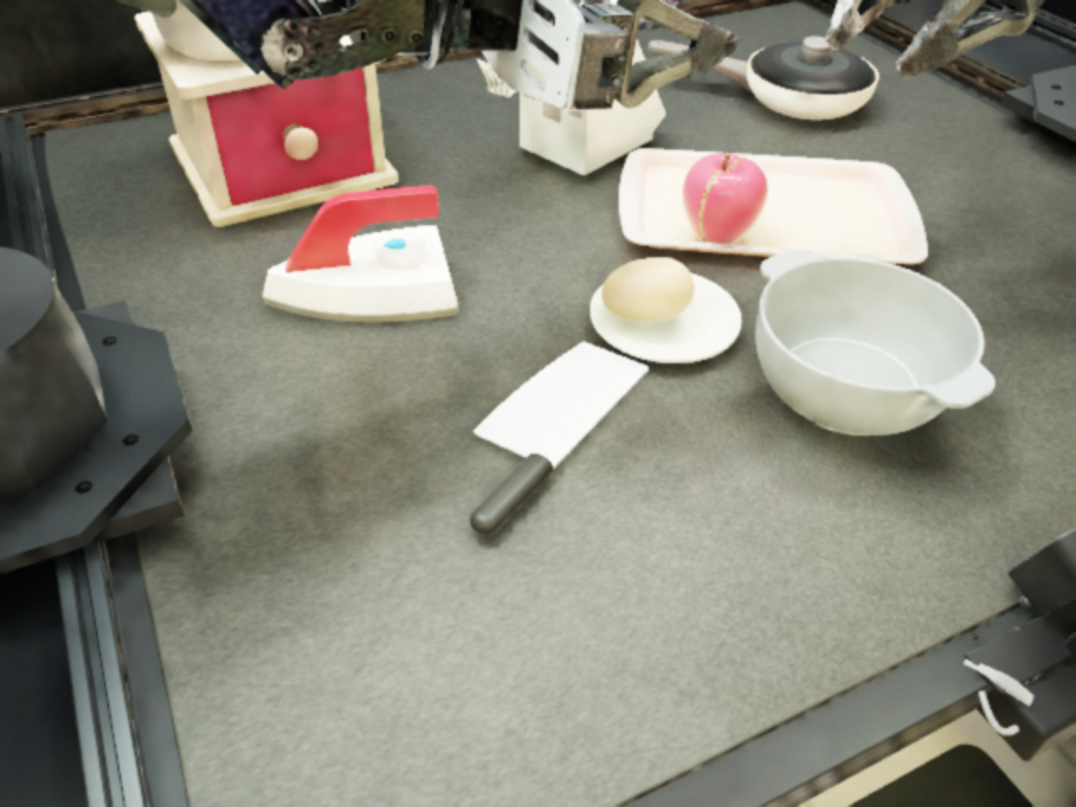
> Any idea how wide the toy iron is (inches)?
4.4 inches
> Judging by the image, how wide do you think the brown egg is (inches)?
1.6 inches
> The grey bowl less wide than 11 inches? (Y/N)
Y
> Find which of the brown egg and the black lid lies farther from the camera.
The black lid
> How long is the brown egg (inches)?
2.3 inches
